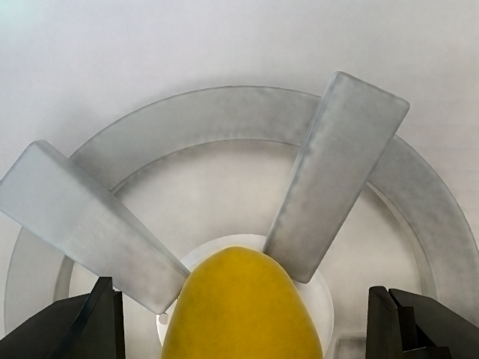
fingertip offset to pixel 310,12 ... right 1.8 centimetres / up 7.2 centimetres / forward 3.5 centimetres
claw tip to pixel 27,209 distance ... 5.6 centimetres
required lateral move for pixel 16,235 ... left
